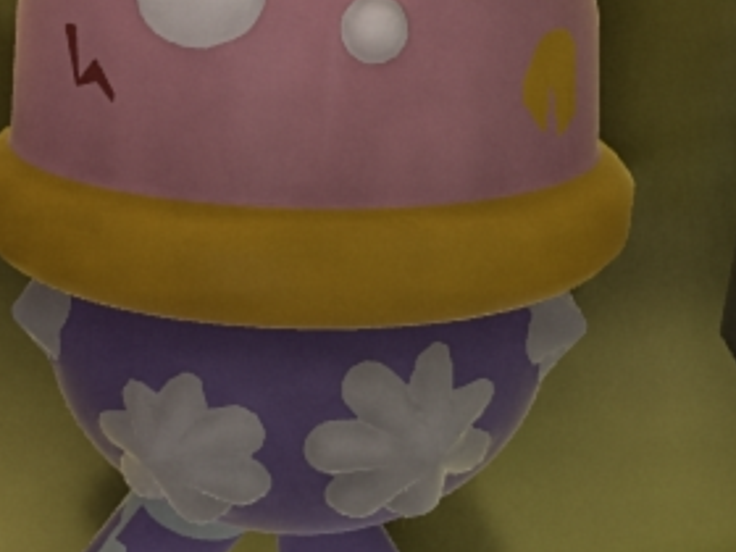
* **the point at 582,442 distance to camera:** 12 cm
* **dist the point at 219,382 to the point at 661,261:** 5 cm
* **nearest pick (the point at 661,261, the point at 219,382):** the point at 219,382
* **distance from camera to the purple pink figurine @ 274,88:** 7 cm
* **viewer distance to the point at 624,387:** 12 cm
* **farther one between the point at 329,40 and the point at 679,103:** the point at 679,103
